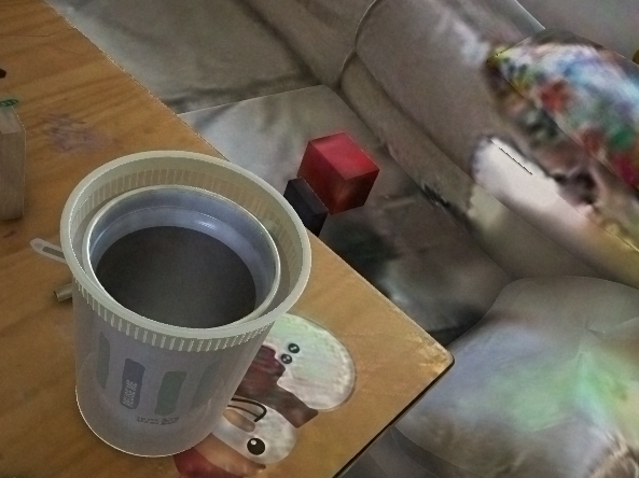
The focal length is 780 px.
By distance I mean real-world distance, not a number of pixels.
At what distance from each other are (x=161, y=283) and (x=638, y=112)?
1.165m

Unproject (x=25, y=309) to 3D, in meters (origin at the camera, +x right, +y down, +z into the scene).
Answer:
(-0.180, 0.043, 0.472)

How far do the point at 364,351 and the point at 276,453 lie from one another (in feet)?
0.341

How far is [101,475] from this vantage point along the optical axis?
1.364 ft

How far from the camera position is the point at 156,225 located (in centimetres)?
41.0

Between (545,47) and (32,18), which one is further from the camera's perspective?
(545,47)

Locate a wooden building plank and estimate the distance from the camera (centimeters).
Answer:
[1,128], 46.4 centimeters

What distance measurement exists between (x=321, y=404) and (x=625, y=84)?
3.755ft

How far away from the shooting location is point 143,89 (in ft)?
2.134

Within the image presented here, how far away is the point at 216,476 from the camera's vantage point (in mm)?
434

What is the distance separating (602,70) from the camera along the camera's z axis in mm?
1440

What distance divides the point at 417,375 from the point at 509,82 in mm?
1121

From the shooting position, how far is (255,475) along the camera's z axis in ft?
1.450

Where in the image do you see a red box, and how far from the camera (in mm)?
[342,179], 1436 mm

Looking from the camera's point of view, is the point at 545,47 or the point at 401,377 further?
the point at 545,47

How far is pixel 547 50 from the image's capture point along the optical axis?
4.924 ft

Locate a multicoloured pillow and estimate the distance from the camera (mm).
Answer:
(629, 137), 1363 mm

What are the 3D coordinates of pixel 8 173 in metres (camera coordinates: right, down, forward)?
(-0.196, -0.041, 0.486)

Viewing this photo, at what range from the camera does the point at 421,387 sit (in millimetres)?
520

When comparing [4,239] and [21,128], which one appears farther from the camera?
[4,239]
